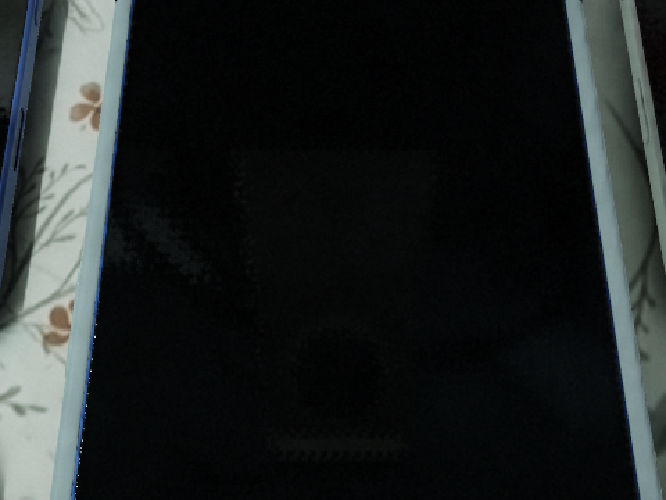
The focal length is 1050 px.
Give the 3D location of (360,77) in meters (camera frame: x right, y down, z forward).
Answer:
(0.004, -0.026, 0.161)

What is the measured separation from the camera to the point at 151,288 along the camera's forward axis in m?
0.14

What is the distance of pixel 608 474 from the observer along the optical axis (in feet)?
0.43

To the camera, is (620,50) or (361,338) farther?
(620,50)

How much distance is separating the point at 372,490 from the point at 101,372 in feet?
0.12

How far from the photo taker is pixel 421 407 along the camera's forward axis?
135 mm

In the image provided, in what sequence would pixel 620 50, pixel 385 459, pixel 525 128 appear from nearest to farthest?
pixel 385 459 < pixel 525 128 < pixel 620 50

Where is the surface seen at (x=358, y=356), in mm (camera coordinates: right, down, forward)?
(3, 14, 138)

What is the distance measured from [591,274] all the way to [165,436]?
0.201 feet

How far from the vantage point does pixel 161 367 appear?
0.14 metres

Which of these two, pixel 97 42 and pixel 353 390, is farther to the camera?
pixel 97 42

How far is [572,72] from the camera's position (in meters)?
0.16

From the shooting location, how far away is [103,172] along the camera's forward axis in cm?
15.1

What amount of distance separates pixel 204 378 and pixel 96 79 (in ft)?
0.46

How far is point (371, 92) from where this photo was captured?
0.16 meters

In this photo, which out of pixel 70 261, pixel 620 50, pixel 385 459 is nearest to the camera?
pixel 385 459

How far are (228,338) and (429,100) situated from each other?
0.160 feet

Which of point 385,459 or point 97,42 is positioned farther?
point 97,42

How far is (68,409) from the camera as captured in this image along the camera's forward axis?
0.13 metres

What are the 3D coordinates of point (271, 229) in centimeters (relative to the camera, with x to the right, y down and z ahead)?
(-0.9, -0.3, 14.7)

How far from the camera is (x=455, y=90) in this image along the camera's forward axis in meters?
0.16

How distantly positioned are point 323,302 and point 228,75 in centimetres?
4.2
